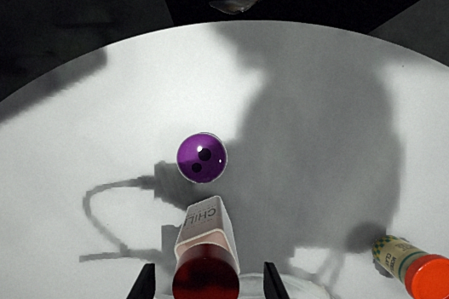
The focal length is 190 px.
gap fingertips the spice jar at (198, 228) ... 3 cm
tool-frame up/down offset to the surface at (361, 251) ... down by 5 cm
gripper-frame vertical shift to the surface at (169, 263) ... down by 7 cm
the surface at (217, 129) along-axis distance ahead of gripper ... 10 cm
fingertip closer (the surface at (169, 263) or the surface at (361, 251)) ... the surface at (169, 263)
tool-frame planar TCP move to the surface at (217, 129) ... right by 1 cm; up by 9 cm
